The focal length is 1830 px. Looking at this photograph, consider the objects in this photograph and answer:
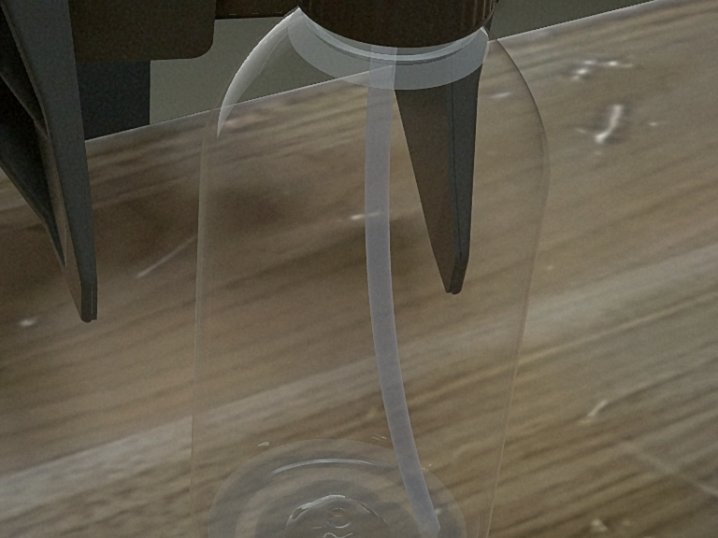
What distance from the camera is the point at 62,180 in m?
0.357

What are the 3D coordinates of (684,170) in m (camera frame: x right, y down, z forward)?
(0.087, -0.026, 0.486)

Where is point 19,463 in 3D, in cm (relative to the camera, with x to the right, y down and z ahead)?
(-7.1, 4.1, 38.1)

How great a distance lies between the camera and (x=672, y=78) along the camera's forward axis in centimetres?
52.3

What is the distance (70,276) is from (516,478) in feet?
0.339

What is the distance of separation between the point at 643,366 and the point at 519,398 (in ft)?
0.107

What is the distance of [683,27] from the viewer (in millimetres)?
547

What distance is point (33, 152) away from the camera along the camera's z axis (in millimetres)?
392

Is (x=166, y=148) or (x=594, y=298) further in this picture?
(x=166, y=148)

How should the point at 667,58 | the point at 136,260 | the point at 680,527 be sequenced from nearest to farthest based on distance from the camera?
1. the point at 680,527
2. the point at 136,260
3. the point at 667,58

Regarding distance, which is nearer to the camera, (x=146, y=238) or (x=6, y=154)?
(x=6, y=154)

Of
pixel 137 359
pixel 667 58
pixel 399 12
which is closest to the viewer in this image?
pixel 399 12

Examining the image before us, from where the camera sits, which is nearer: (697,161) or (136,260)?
(136,260)

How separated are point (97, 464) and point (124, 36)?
0.100 m

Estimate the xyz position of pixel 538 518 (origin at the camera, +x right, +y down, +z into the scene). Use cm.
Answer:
(3.7, 5.2, 38.0)

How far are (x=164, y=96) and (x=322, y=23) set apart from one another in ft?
5.954

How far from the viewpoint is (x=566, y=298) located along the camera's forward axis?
0.439m

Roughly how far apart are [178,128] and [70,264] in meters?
0.125

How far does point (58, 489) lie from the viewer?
1.232 ft

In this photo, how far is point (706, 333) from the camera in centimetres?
43.3

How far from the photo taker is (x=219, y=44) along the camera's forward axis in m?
2.177

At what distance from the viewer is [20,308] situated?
420 millimetres

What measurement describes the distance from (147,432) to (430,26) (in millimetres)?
144
